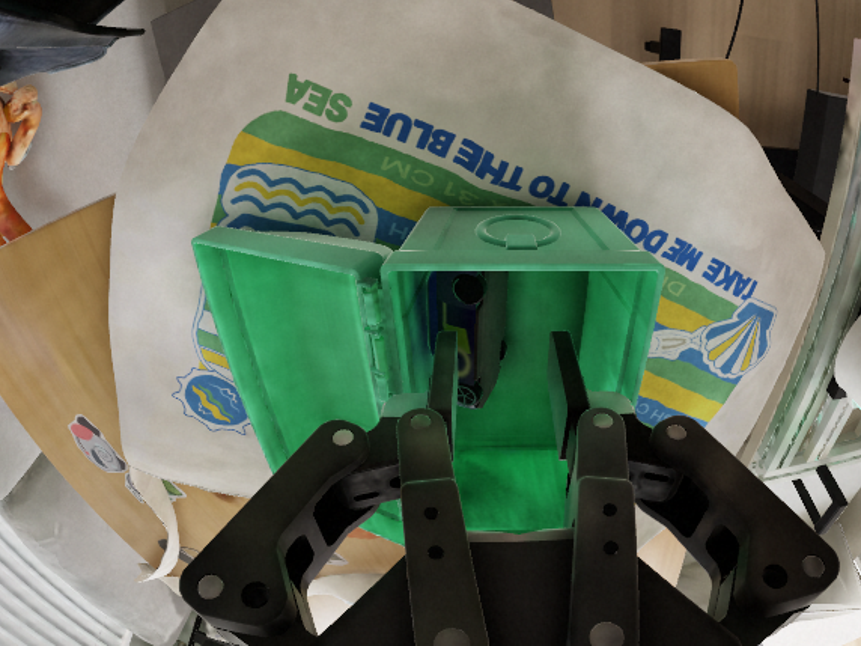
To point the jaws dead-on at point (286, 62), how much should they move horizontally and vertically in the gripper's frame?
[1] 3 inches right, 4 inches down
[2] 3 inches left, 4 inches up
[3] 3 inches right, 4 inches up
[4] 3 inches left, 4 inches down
2

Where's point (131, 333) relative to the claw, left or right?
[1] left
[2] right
1

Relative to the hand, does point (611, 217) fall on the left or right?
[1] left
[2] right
2

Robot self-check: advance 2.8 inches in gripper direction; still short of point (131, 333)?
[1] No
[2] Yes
1

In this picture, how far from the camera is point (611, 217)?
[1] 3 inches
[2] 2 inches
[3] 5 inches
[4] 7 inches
4

